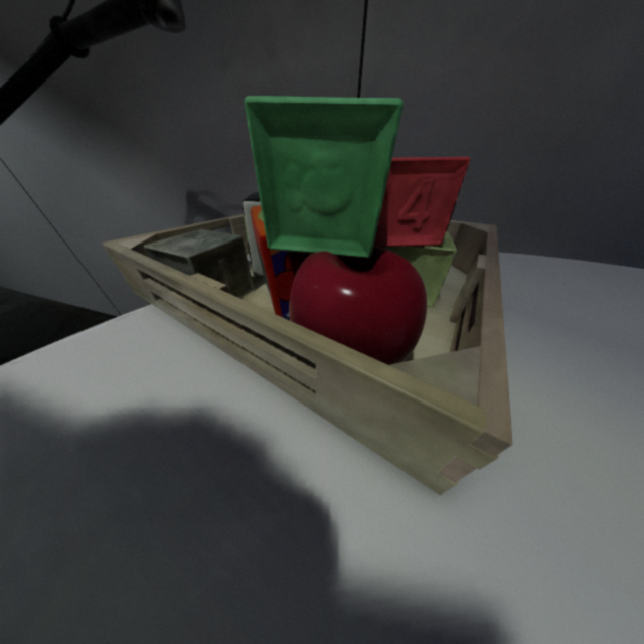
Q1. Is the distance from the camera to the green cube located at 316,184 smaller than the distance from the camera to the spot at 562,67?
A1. yes

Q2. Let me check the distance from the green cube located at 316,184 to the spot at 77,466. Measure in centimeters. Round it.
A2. approximately 17 cm

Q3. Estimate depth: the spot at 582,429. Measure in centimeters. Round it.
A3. approximately 10 cm

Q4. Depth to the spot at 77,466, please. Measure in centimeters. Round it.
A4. approximately 9 cm

